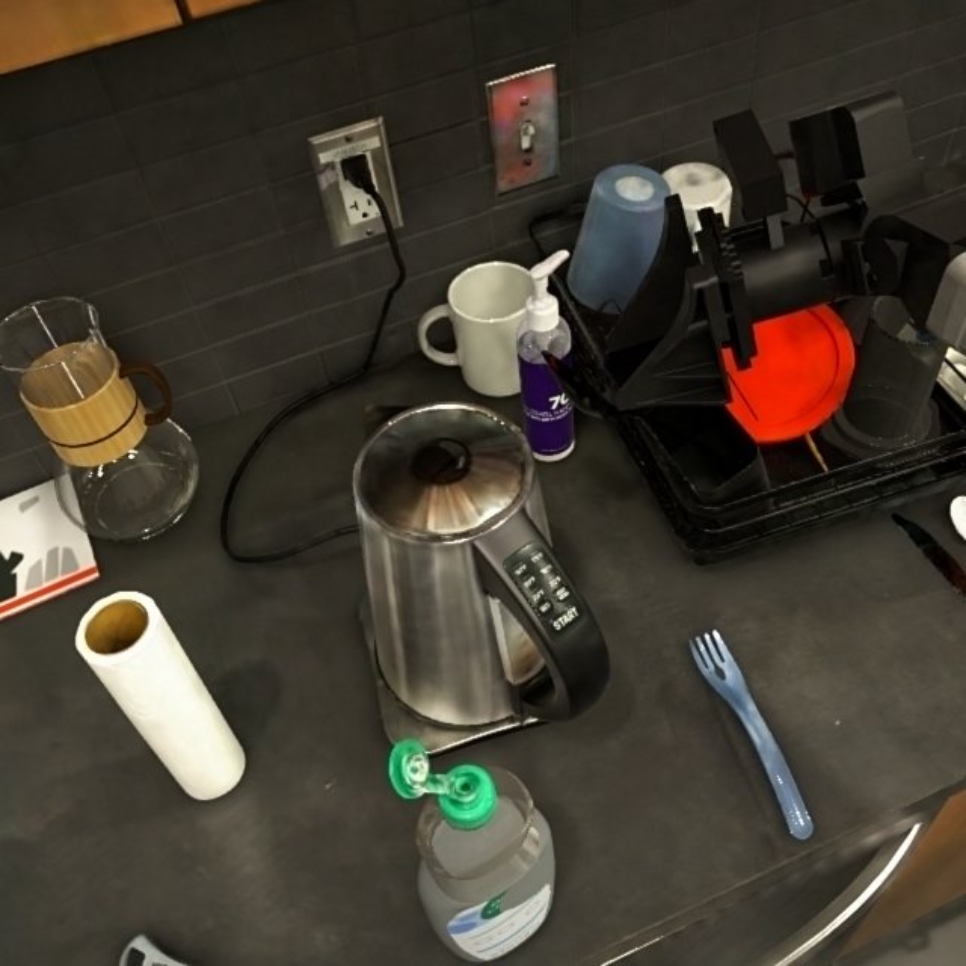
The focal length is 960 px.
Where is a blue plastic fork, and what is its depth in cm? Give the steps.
Position in the image: (734, 696)
Endpoints: (709, 651), (810, 833)
Span in the image = sqrt((810 - 709)^2 + (833 - 651)^2) = 208 px
Real span ≈ 15.3 cm
Depth = focal length * real span / span in the image = 960 * 15.3 / 208 = 70.6 cm
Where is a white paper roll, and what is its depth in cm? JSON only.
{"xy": [153, 660], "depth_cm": 59.3}
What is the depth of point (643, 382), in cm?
66.2
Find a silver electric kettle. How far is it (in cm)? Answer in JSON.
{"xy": [438, 529], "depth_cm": 57.7}
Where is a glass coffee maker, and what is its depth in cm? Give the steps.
Position in the image: (95, 417)
Endpoints: (51, 297), (153, 535)
Span in the image = sqrt((153 - 51)^2 + (535 - 297)^2) = 259 px
Real span ≈ 22.6 cm
Depth = focal length * real span / span in the image = 960 * 22.6 / 259 = 83.8 cm
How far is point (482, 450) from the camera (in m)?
0.61
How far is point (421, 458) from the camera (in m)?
0.61
